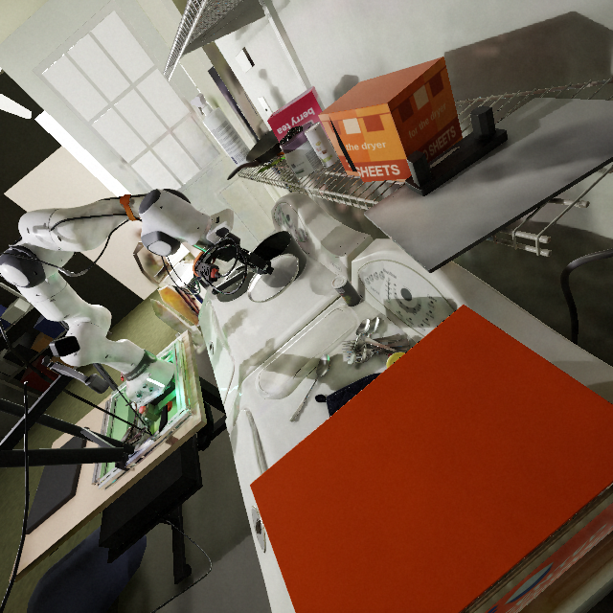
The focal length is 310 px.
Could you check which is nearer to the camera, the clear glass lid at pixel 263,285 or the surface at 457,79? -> That's the surface at 457,79.
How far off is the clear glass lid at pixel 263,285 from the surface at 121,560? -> Roughly 187.7cm in a straight line.
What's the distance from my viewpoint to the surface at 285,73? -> Maybe 108.7cm.
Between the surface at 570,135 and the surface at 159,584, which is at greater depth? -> The surface at 159,584, by depth.
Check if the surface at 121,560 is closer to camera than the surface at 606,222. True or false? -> false
